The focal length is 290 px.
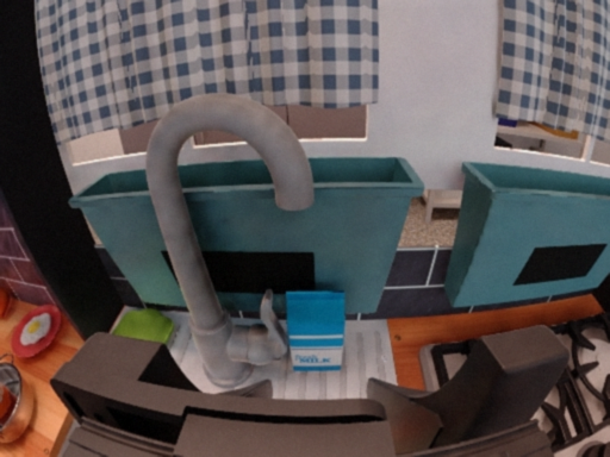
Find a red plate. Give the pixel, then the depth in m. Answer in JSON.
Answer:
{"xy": [55, 312], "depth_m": 0.286}

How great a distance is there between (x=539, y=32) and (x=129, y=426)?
281mm

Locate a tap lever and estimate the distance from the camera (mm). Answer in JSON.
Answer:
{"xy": [273, 339], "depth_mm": 216}

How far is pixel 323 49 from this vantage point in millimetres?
156

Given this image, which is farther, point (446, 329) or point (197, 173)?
point (446, 329)

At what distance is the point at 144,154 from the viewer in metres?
0.211

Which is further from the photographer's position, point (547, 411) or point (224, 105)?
point (547, 411)

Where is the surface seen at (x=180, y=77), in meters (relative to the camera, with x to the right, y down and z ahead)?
(-0.083, -0.101, 0.166)

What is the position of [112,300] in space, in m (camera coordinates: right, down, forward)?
(-0.234, 0.087, 0.296)

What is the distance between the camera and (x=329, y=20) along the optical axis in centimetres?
14.5

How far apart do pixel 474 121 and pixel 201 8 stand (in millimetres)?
207

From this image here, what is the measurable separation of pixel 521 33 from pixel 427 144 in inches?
4.49

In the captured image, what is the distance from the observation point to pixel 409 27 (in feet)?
0.499

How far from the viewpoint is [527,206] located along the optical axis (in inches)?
6.49

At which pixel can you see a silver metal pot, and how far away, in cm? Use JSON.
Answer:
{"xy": [8, 379], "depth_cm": 18.7}

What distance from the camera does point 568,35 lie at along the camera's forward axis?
4.91 inches

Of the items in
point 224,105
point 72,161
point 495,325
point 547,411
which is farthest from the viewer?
point 495,325

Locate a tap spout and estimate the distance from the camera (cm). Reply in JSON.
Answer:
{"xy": [166, 150], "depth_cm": 13.4}

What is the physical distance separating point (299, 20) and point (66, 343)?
1.356 ft

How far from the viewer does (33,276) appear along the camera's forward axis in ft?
0.878

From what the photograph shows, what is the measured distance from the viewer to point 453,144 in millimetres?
193
